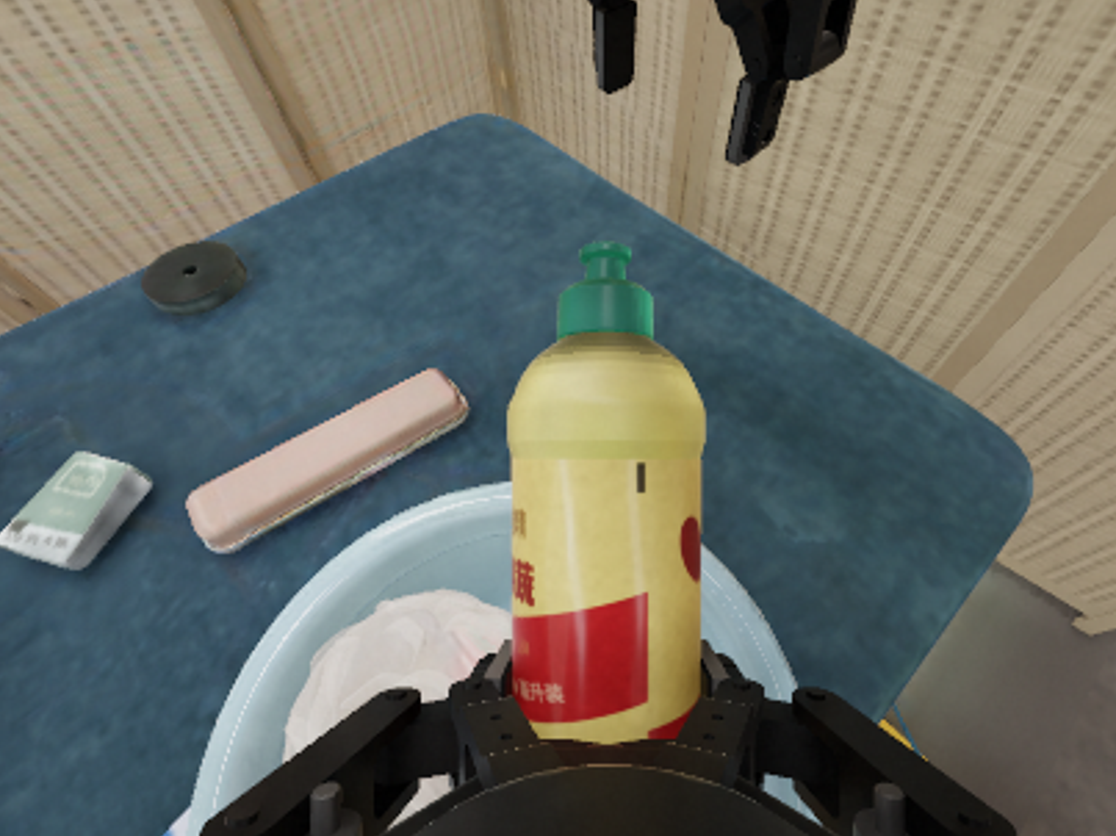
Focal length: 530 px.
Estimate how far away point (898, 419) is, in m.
0.42
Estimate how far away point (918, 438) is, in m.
0.41
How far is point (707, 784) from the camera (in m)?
0.06
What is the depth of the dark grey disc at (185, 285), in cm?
48.3
